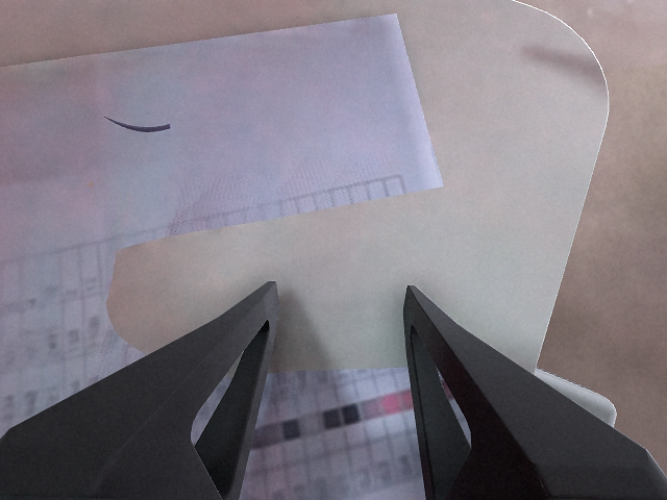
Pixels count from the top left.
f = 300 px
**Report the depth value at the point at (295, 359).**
approximately 0.119 meters

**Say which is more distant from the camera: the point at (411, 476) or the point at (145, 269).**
the point at (145, 269)

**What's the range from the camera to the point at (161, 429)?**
approximately 0.051 meters

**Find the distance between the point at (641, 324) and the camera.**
approximately 0.958 meters

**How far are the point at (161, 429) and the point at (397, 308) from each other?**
approximately 0.088 meters

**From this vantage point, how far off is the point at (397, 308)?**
approximately 0.121 meters

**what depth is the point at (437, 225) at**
approximately 0.126 meters

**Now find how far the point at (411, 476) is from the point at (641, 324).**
approximately 1.320 meters

